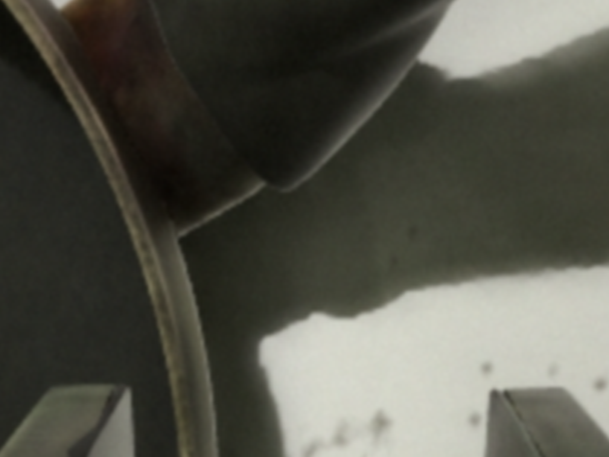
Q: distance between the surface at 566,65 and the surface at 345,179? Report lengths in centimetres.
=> About 3.9 centimetres.
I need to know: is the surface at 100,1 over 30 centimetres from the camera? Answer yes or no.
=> No
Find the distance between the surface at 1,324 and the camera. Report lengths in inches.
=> It's 8.0 inches away.
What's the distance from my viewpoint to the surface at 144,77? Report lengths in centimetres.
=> 14.3 centimetres or so.
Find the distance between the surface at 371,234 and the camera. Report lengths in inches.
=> It's roughly 6.8 inches from the lens.
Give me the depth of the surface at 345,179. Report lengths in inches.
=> It's roughly 6.8 inches from the lens.
